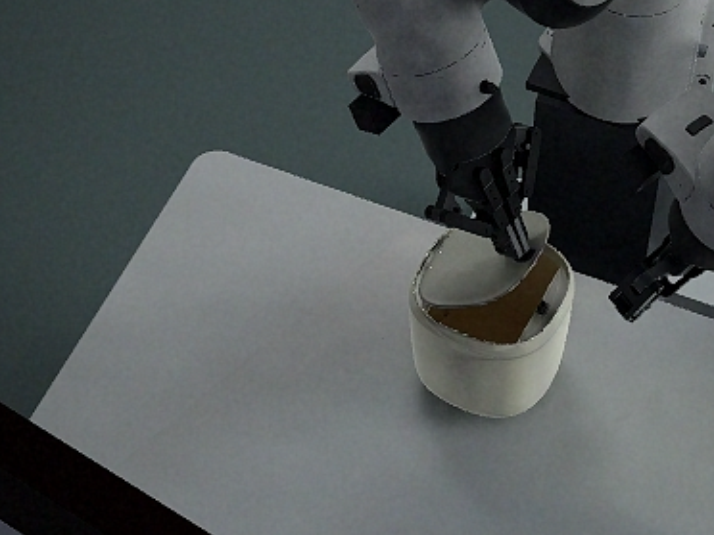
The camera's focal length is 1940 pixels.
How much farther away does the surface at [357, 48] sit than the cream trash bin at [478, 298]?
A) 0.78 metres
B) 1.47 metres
B)

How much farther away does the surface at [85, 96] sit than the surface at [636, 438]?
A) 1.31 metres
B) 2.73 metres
A)

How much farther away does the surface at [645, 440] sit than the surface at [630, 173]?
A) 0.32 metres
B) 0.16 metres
A)

